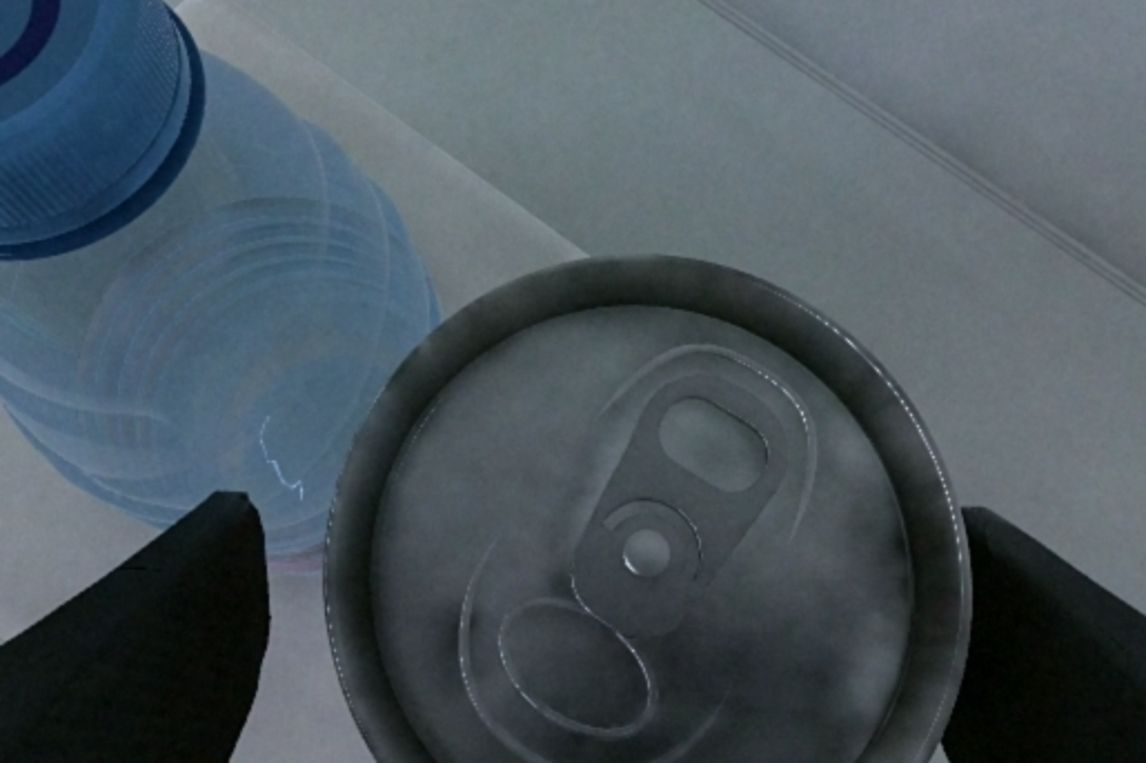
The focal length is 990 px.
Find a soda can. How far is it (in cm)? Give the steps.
Location: (617, 546)
Endpoints: (325, 551), (967, 551)
Apparent span = 967 - 325 = 642 px
Physical span ~ 5.5 cm
Distance from the camera = focal length * physical span / apparent span = 990 * 5.5 / 642 = 8.5 cm
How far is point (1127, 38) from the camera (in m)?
0.326
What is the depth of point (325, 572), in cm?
8.2
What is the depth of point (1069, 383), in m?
0.396
